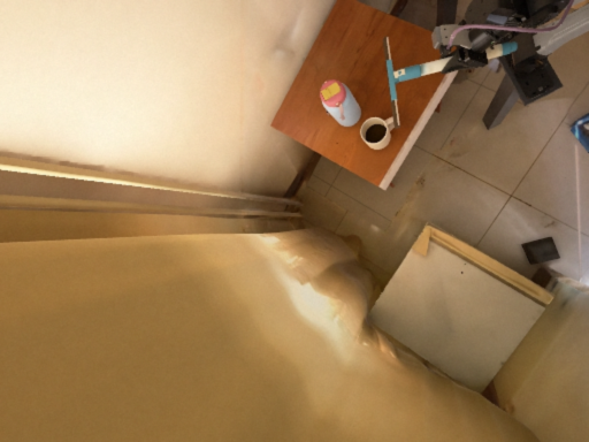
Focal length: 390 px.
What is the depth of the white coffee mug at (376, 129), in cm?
118.2
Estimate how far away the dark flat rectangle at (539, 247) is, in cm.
162.5
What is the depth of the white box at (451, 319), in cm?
137.3
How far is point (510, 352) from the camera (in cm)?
130.1
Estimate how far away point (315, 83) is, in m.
1.32
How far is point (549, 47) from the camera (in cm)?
93.4
